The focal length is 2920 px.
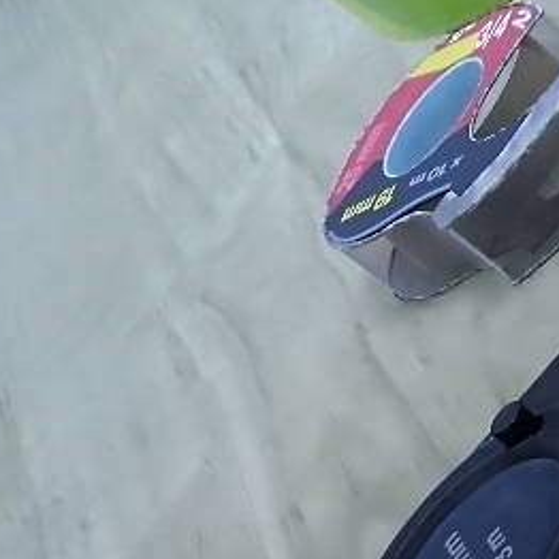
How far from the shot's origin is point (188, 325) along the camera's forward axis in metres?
0.682

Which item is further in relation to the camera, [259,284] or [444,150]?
[259,284]

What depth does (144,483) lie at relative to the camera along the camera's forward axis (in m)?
0.637

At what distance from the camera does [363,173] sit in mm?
583

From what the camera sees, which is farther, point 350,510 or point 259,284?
point 259,284

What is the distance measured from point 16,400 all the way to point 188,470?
0.155 m

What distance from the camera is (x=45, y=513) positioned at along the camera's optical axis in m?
0.681

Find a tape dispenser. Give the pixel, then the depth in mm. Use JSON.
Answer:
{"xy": [451, 141], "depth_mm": 552}

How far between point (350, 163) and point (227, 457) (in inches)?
2.60

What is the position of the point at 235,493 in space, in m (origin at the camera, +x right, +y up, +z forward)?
(-0.009, -0.043, 0.586)

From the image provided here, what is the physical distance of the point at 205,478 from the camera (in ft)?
1.987

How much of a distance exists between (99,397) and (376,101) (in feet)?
0.331

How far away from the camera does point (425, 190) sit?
0.546m

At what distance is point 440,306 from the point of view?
55.8 cm

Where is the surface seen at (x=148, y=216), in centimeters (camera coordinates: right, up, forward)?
(-3.5, 1.7, 77.1)

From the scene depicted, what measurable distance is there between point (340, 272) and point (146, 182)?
18.6cm

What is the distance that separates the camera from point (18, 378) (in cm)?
77.6
